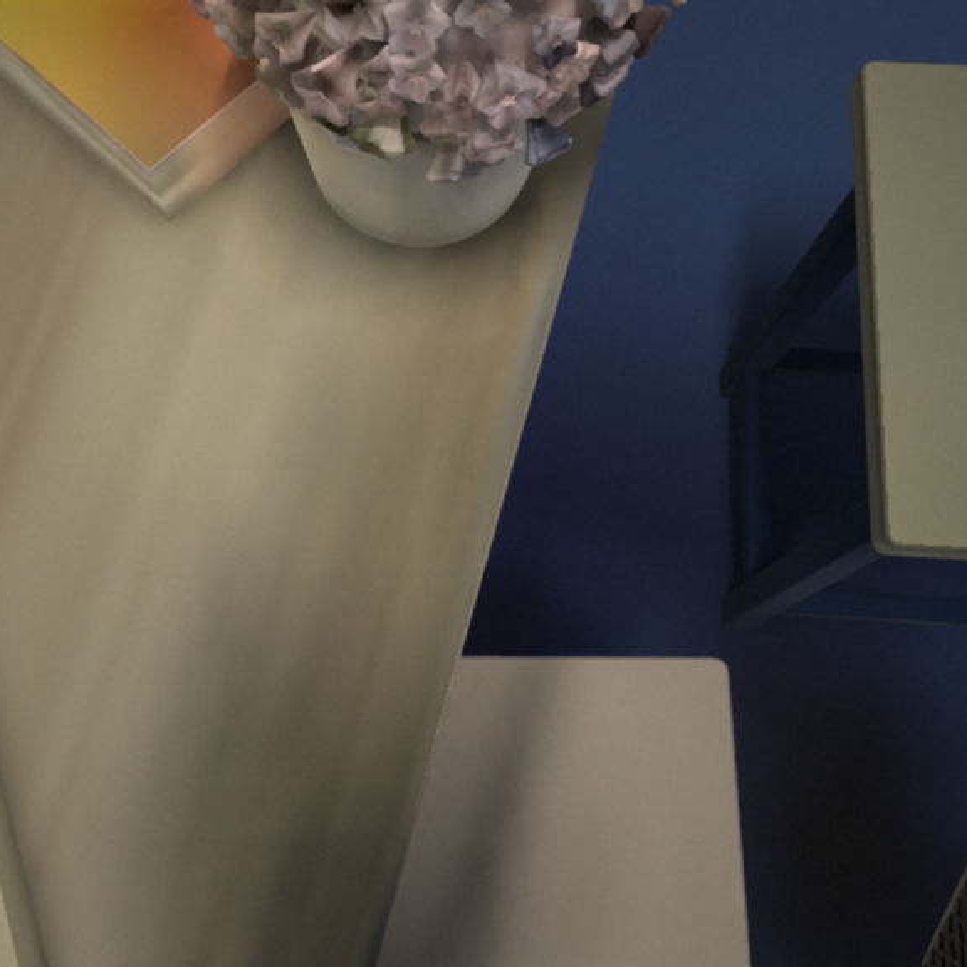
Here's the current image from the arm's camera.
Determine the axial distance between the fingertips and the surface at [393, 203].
227 mm.

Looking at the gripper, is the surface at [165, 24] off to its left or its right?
Left.

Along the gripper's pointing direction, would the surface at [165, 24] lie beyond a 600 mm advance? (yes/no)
No.

